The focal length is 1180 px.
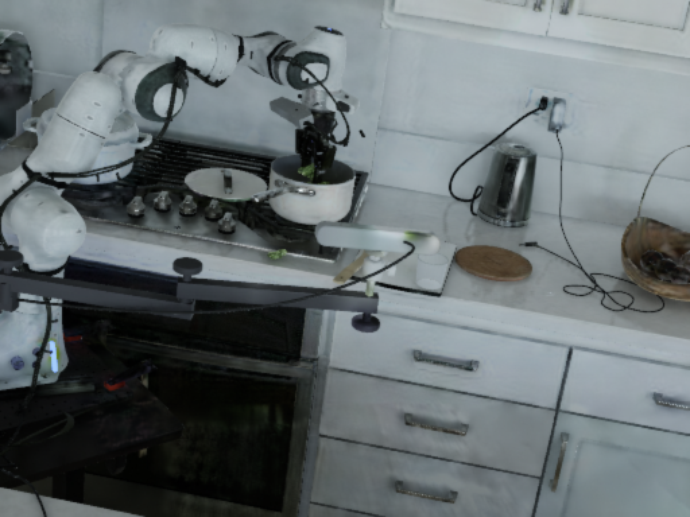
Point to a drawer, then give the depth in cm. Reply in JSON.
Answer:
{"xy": [514, 372], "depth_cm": 265.6}

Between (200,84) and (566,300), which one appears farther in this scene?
(200,84)

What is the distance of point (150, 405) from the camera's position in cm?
241.4

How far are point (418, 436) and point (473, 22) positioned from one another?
96.9 cm

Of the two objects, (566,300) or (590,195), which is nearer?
(566,300)

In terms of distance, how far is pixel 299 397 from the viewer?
275.7 cm

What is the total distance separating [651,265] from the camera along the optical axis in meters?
2.782

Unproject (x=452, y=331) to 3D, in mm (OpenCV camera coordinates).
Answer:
(241, 165, 2641)

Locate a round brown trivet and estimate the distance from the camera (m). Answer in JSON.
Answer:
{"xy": [512, 264], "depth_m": 2.773}

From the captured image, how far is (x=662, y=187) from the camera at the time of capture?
306.3 centimetres

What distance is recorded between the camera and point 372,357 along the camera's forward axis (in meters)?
2.698

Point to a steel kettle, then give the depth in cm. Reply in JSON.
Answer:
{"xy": [508, 174], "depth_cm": 290.3}

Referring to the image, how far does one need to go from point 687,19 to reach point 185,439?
59.94 inches

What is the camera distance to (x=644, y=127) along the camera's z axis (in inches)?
119.39

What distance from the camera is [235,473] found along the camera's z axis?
286.9 cm

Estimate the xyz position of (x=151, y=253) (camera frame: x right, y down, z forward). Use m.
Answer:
(-0.438, -0.011, 2.662)

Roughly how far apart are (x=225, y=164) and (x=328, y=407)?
771 millimetres

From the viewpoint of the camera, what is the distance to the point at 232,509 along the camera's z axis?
291.4 cm

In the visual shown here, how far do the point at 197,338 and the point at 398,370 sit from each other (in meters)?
0.474

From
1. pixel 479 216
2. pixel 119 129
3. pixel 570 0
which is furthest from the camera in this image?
pixel 479 216
